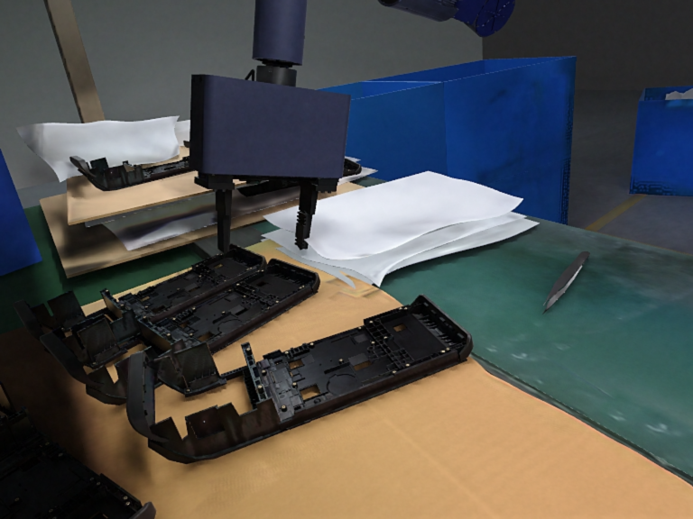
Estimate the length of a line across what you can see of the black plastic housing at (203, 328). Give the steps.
True size ≈ 20.9 cm
Endpoints: (69, 373), (318, 291)
Size in pixels = √((318 - 69)² + (373 - 291)²) = 262 px
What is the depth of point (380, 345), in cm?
37.3
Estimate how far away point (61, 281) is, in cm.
63.8
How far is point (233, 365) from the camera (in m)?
0.399
